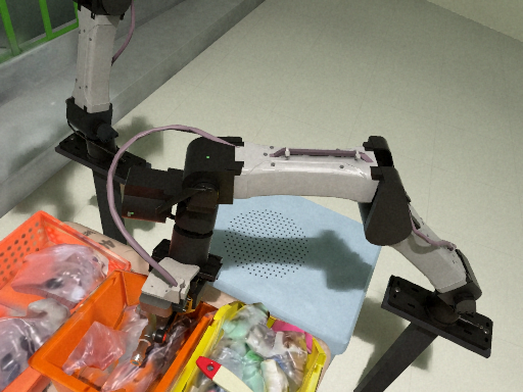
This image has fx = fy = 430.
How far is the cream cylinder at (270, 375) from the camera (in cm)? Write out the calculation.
Real size ≈ 3.3 cm
Endpoints: (261, 375), (285, 375)
Size in the image = 285 - 261 = 24 px
Distance = focal length * real size / size in the image = 430 * 3.3 / 24 = 59.1 cm
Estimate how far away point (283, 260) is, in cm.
101.8
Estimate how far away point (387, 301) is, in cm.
83.5
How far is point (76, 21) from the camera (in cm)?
186.3
